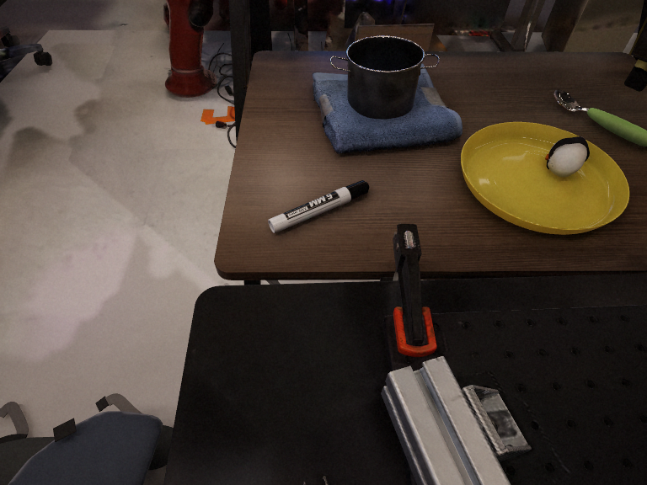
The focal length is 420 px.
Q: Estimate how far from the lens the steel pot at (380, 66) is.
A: 0.567 m
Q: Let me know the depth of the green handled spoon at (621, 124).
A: 0.543 m
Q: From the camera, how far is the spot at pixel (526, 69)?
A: 0.661 m
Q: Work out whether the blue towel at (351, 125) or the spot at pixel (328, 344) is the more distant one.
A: the blue towel at (351, 125)
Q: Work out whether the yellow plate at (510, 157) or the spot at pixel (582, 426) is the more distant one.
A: the yellow plate at (510, 157)
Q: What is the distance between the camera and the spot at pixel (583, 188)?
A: 0.482 m
